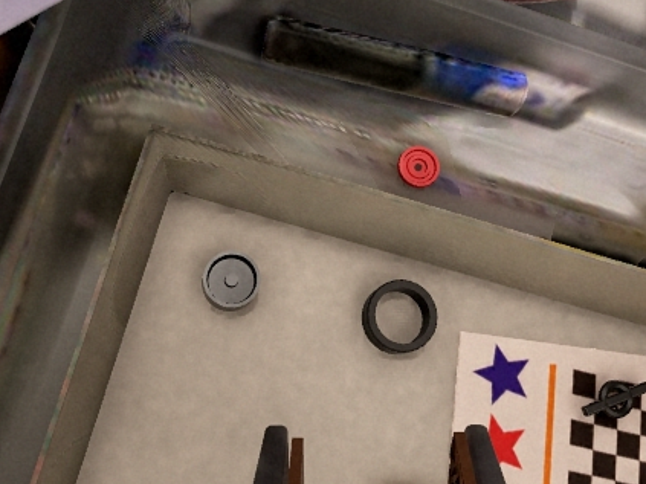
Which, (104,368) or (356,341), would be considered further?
(356,341)

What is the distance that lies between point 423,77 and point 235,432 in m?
0.117

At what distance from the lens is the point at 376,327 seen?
0.258 meters

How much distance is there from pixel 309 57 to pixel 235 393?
0.328 ft

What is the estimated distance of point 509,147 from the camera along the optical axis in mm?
289

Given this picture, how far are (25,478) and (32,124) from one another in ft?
0.309

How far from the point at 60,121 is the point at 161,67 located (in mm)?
41

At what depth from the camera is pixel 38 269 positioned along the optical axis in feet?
0.820

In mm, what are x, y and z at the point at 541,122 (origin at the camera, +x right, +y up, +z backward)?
(69, 38, -286)

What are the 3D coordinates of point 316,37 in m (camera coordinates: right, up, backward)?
(-0.002, 0.060, -0.267)

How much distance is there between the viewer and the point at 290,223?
0.269 metres

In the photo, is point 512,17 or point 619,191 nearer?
point 512,17

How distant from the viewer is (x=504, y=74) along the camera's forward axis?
27.2 centimetres

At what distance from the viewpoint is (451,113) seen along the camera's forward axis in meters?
0.287

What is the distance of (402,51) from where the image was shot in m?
0.269

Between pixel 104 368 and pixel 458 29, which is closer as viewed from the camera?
pixel 104 368

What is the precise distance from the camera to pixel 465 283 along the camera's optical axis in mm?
274
